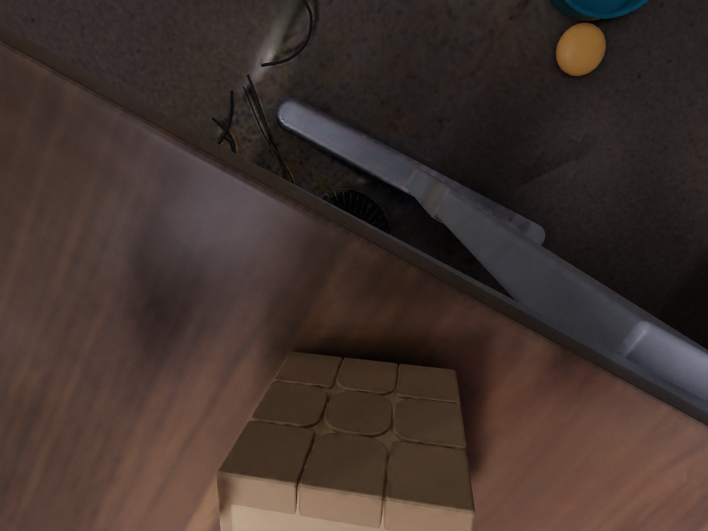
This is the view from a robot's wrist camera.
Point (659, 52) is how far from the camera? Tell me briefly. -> Approximately 0.90 m.
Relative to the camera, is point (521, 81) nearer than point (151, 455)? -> no
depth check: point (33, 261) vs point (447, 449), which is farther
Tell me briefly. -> Point (33, 261), by depth.
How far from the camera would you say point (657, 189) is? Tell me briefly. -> The camera is 0.99 m from point (657, 189).
